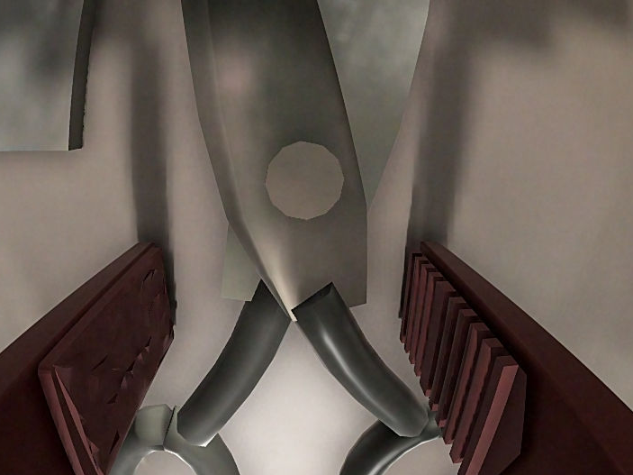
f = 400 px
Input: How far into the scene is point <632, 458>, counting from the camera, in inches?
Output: 0.9 in
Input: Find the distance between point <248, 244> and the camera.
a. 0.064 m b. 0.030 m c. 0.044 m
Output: a
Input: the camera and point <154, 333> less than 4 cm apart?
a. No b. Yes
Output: a
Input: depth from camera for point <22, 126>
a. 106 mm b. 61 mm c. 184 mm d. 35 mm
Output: b
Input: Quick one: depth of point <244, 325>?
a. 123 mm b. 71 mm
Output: b
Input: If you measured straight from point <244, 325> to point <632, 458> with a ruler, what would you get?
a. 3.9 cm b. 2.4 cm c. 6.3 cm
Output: c
